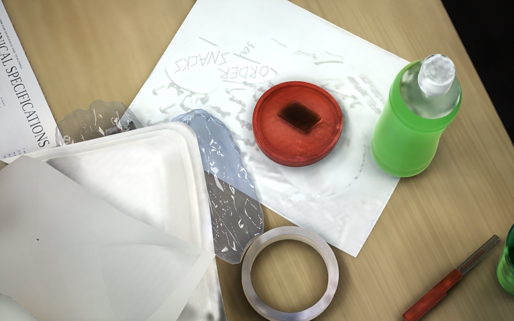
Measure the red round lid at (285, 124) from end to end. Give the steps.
Actual size: about 9.2 cm
Endpoints: (252, 124), (343, 124)
Size in pixels = 343 - 252 = 91 px
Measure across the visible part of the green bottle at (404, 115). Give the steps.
Actual size: about 5.9 cm
Endpoints: (384, 106), (442, 133)
Size in pixels = sqrt((442 - 384)^2 + (133 - 106)^2) = 64 px
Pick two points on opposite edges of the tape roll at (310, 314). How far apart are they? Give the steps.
Actual size: about 9.4 cm
Endpoints: (241, 273), (338, 273)
Size in pixels = 338 - 241 = 97 px
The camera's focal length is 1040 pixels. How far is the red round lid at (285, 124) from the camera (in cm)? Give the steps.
Depth = focal length * actual size / size in pixels = 1040 * 9.2 / 91 = 105.1 cm
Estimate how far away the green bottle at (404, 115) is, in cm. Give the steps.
Depth = focal length * actual size / size in pixels = 1040 * 5.9 / 64 = 95.9 cm
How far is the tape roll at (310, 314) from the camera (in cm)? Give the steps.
Depth = focal length * actual size / size in pixels = 1040 * 9.4 / 97 = 100.8 cm
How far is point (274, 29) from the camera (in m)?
1.11
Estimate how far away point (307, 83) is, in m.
1.08
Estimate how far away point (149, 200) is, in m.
0.94
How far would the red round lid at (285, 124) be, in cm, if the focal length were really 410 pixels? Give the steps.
Depth = focal length * actual size / size in pixels = 410 * 9.2 / 91 = 41.5 cm
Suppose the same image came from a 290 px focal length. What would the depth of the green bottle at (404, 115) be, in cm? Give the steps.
Depth = focal length * actual size / size in pixels = 290 * 5.9 / 64 = 26.7 cm
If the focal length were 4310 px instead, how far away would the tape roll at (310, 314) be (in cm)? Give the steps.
Depth = focal length * actual size / size in pixels = 4310 * 9.4 / 97 = 417.7 cm
